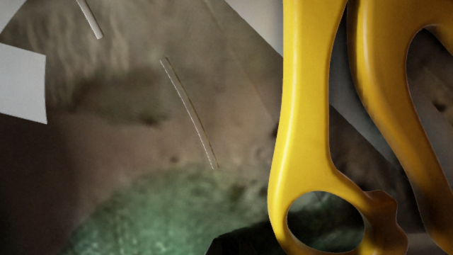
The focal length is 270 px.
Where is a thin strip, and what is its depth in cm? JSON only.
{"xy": [199, 127], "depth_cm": 8.2}
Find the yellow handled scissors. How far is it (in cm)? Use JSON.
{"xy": [299, 172], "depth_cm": 7.1}
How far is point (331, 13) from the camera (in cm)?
6.1
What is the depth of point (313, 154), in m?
0.070
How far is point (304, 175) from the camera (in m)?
0.072
